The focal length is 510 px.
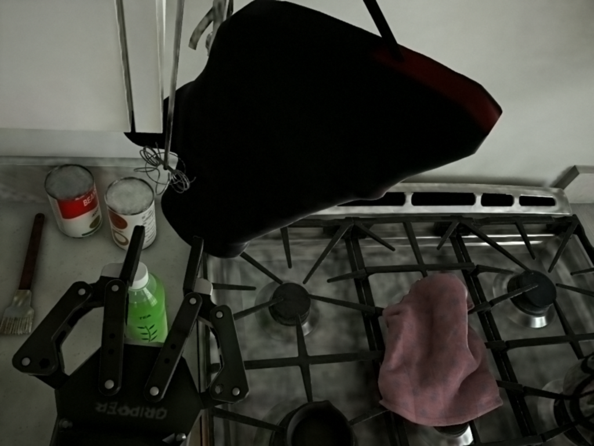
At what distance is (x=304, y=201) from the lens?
0.372 m

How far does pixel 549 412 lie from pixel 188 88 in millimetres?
818

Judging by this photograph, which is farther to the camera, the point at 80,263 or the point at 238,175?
the point at 80,263

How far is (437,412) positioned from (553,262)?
0.407m

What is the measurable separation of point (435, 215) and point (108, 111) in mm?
796

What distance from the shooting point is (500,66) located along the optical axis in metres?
0.791

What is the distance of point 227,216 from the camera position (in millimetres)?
451

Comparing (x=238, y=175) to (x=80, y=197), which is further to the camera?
(x=80, y=197)

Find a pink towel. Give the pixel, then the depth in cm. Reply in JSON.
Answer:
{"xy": [424, 374], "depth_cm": 77.7}

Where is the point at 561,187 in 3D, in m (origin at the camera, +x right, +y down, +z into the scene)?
(0.565, -0.076, 1.083)

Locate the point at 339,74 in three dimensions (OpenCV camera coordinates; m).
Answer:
(0.023, -0.082, 0.280)

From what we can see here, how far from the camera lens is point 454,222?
973 mm

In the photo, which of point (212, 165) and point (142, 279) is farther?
point (142, 279)

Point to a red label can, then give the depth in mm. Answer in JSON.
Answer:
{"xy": [63, 185], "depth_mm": 784}

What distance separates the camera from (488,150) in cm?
96.5

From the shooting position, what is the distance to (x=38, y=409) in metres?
0.699

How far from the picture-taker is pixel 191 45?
0.564m

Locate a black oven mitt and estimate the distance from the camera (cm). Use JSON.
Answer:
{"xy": [322, 126], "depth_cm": 31.1}

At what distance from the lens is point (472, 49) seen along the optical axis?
2.474 ft

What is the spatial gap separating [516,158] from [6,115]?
0.916 m

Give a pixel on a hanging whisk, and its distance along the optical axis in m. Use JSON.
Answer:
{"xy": [167, 140], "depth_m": 0.385}
